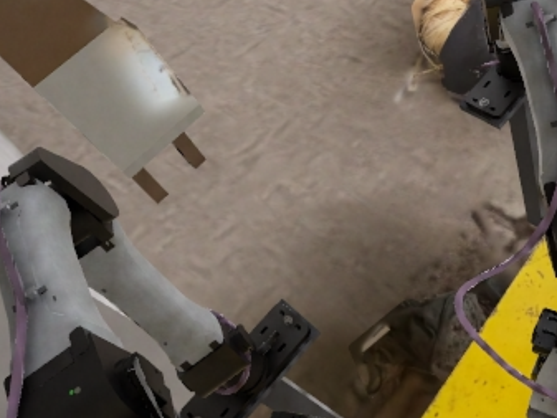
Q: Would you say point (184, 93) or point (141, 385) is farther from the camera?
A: point (184, 93)
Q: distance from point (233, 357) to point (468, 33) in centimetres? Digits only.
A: 112.4
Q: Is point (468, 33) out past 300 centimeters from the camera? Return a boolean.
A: false
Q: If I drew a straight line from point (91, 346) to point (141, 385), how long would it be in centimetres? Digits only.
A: 4.4
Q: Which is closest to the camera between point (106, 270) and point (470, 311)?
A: point (106, 270)
